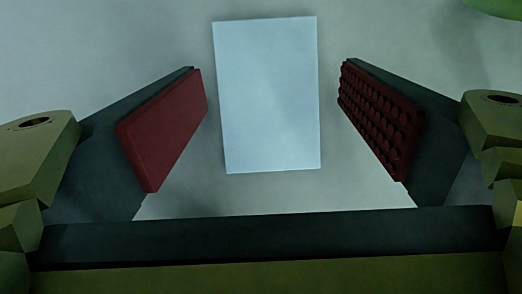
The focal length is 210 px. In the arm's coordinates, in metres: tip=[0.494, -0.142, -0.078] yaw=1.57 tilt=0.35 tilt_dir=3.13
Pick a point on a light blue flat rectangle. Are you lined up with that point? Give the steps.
Light blue flat rectangle: pixel (265, 97)
Going straight down, the gripper lands at: (271, 84)
Gap right in the picture ≈ -0.004 m
Gap up in the picture ≈ -0.007 m
Picture right, in the arm's axes = (cos(yaw), sin(yaw)) = (cos(1.57), sin(1.57)) = (0.001, 1.000)
Picture up, in the arm's axes = (-sin(yaw), cos(yaw)) = (-1.000, 0.001)
Move = gap right · picture right + gap up · picture up = -0.004 · (0.001, 1.000) + (-0.007) · (-1.000, 0.001) = (0.007, -0.004) m
Goal = tip + move = (0.494, -0.142) + (0.007, -0.004) = (0.501, -0.146) m
Length of the move = √(0.007² + (-0.004)²) = 0.008 m
Lined up (within 0.02 m)? 0.008 < 0.02, so yes
